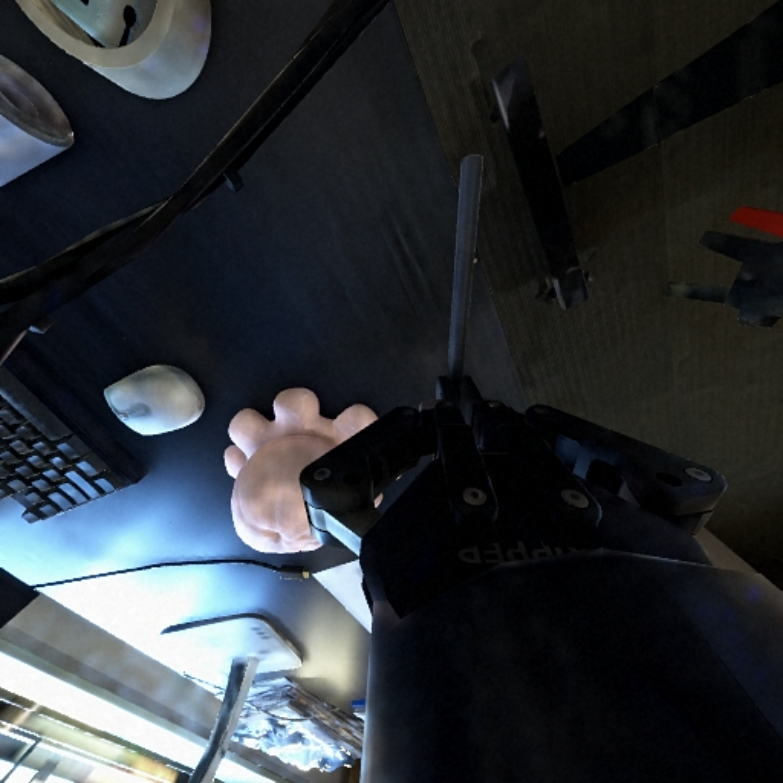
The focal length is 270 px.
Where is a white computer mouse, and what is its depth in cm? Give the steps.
Pixel: (179, 401)
Edges: (121, 419), (195, 382)
Size in pixels = √((195 − 121)² + (419 − 382)²) = 83 px
Actual size ≈ 7.4 cm
Depth = focal length × actual size ÷ size in pixels = 270 × 7.4 ÷ 83 = 24.1 cm
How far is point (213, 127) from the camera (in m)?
0.184
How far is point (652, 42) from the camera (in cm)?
65.1
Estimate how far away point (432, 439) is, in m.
0.121
